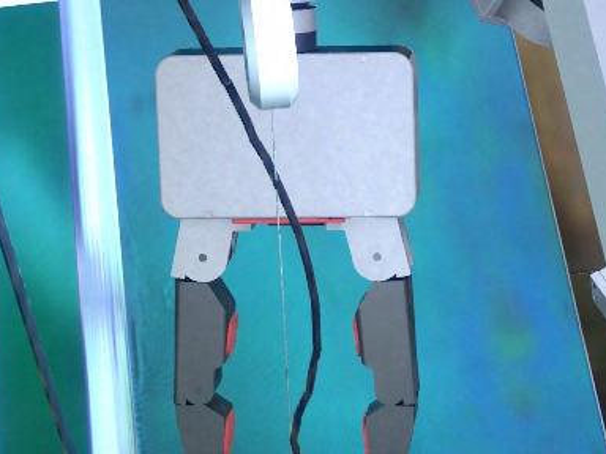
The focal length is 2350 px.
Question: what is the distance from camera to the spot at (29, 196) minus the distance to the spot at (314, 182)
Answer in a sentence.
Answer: The spot at (29, 196) is more remote from the camera than the spot at (314, 182) by 0.65m.

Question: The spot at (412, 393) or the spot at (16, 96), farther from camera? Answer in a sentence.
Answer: Looking at the spot at (412, 393) and the spot at (16, 96), the one further back is the spot at (16, 96).

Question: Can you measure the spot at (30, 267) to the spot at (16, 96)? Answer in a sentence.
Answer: Going straight from the spot at (30, 267) to the spot at (16, 96) covers 0.21m.

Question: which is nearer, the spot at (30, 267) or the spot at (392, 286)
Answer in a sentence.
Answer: Out of the spot at (30, 267) and the spot at (392, 286), closest to the camera is the spot at (392, 286).

